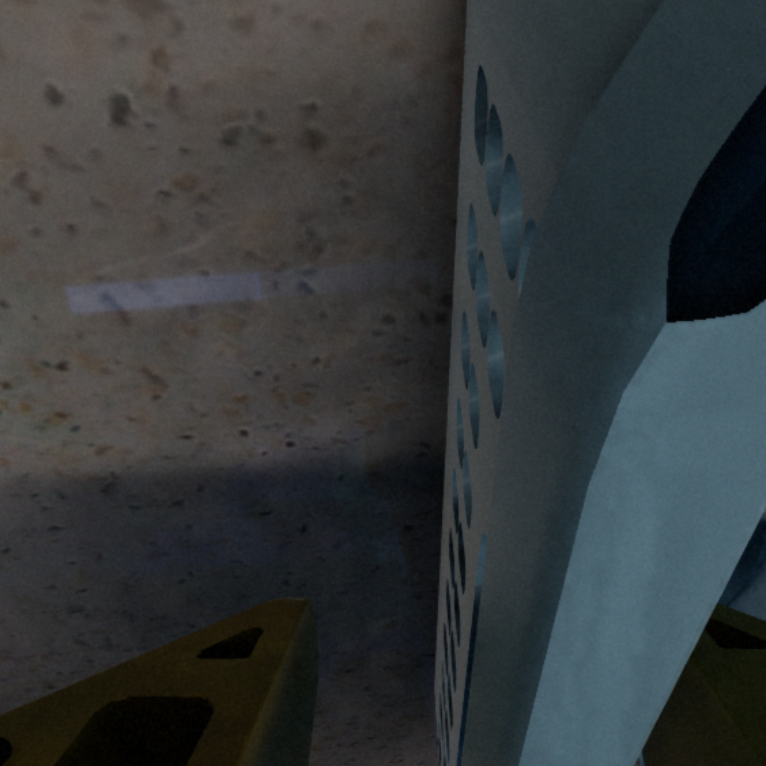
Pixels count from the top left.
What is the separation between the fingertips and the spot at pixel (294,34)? About 7.5 cm
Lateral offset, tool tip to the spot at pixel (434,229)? Left by 0.5 cm
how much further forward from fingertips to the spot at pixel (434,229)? About 4.2 cm
